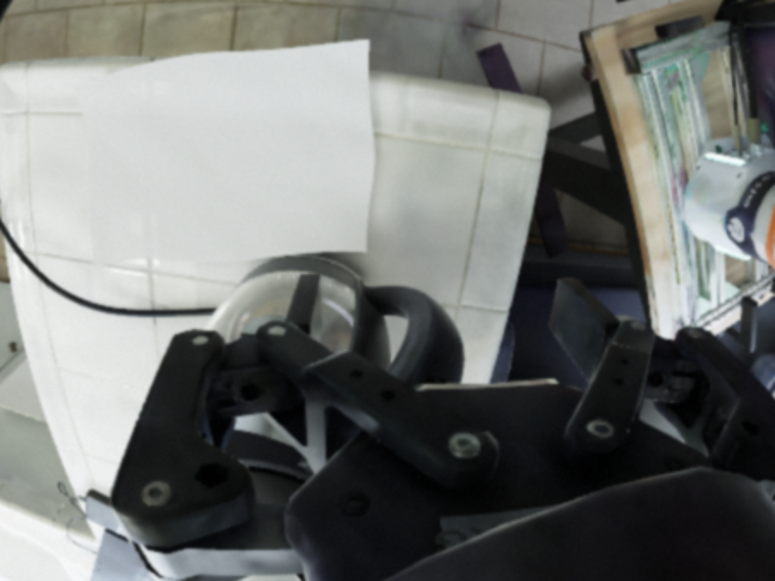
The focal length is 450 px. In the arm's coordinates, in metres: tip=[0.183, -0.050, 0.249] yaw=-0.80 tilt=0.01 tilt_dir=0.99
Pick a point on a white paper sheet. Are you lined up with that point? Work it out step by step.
White paper sheet: at (175, 139)
Spot straight below the gripper: (395, 174)
Gap right in the picture ≈ -0.197 m
Gap up in the picture ≈ 0.030 m
Picture right, in the arm's axes = (cos(yaw), sin(yaw)) = (cos(-0.80), sin(-0.80)) = (0.697, -0.717)
Picture up, in the arm's axes = (-sin(yaw), cos(yaw)) = (0.717, 0.697)
Move = gap right · picture right + gap up · picture up = -0.197 · (0.697, -0.717) + 0.030 · (0.717, 0.697) = (-0.116, 0.162) m
New position = tip + move = (0.183, -0.050) + (-0.116, 0.162) = (0.067, 0.112) m
Distance to move = √((-0.116)² + 0.162²) = 0.199 m
Lined up (within 0.02 m)? 0.199 ≥ 0.02, so no
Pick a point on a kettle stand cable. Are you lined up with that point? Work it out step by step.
Kettle stand cable: at (172, 312)
Spot straight below the gripper: (395, 174)
Gap right in the picture ≈ -0.215 m
Gap up in the picture ≈ -0.141 m
Picture right, in the arm's axes = (cos(yaw), sin(yaw)) = (cos(-0.80), sin(-0.80)) = (0.697, -0.717)
Picture up, in the arm's axes = (-sin(yaw), cos(yaw)) = (0.717, 0.697)
Move = gap right · picture right + gap up · picture up = -0.215 · (0.697, -0.717) + (-0.141) · (0.717, 0.697) = (-0.251, 0.056) m
New position = tip + move = (0.183, -0.050) + (-0.251, 0.056) = (-0.068, 0.006) m
Distance to move = √((-0.251)² + 0.056²) = 0.257 m
Lined up (within 0.02 m)? 0.257 ≥ 0.02, so no
